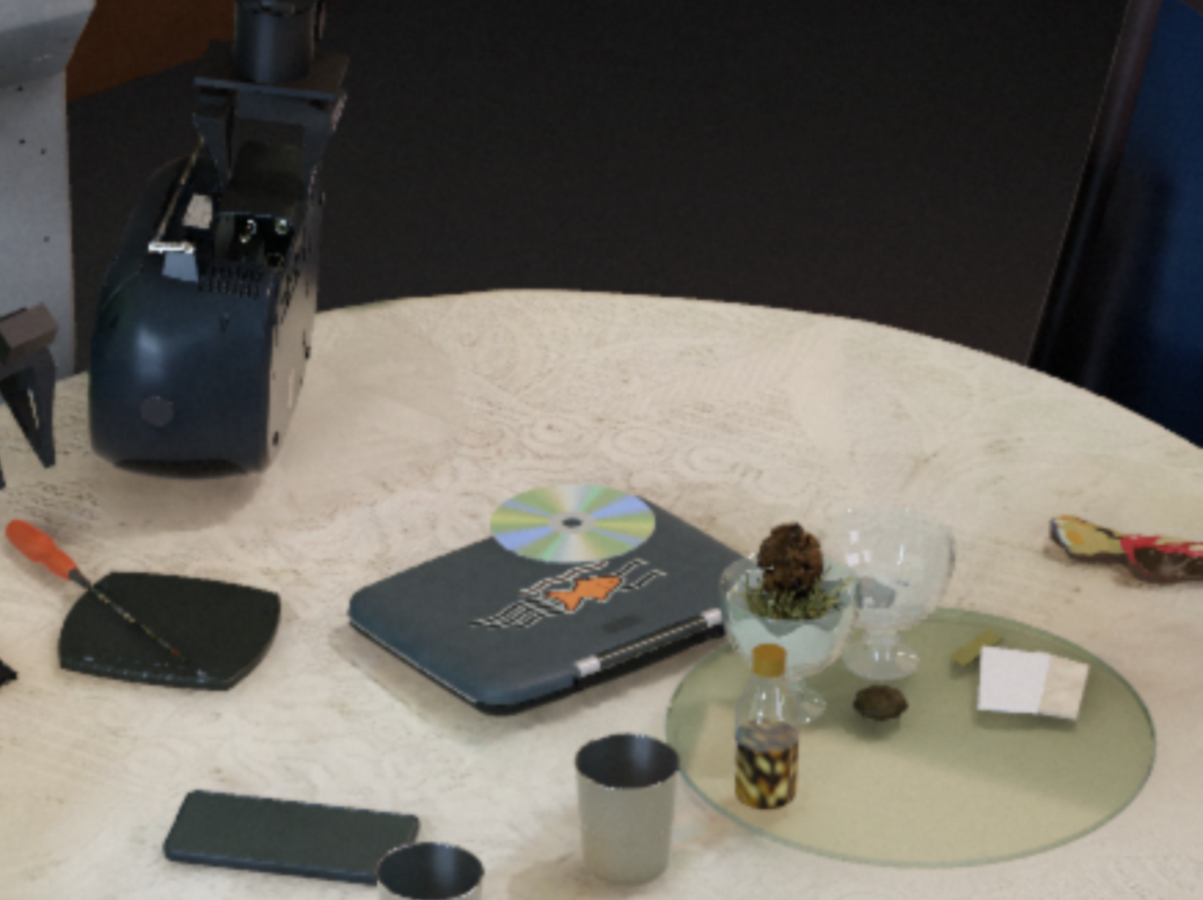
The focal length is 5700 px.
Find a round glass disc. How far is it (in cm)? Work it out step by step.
Location: (1041, 780)
Opposite edges: (685, 782), (1145, 705)
Span in the image = sqrt((1145 - 685)^2 + (782 - 705)^2) = 466 px
True span ≈ 33.5 cm
Depth = focal length * true span / span in the image = 5700 * 33.5 / 466 = 409.8 cm
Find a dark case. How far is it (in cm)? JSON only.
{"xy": [450, 604], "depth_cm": 404.5}
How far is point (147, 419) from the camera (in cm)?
415.7
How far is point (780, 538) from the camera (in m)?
3.912
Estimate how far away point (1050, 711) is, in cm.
395.1
